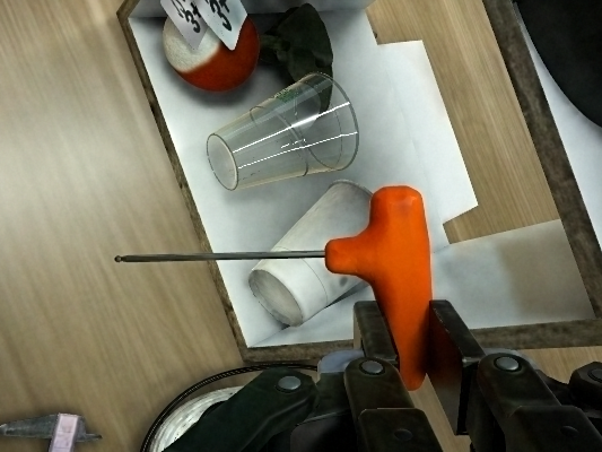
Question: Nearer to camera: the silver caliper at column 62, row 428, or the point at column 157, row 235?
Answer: The silver caliper at column 62, row 428

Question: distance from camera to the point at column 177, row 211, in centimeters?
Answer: 46.8 cm

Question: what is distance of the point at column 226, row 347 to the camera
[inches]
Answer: 18.4 in

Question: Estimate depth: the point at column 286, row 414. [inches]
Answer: 4.3 in

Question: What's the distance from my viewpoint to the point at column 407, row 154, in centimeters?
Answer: 63.4 cm

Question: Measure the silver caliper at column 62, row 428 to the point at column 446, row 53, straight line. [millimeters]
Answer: 631 mm

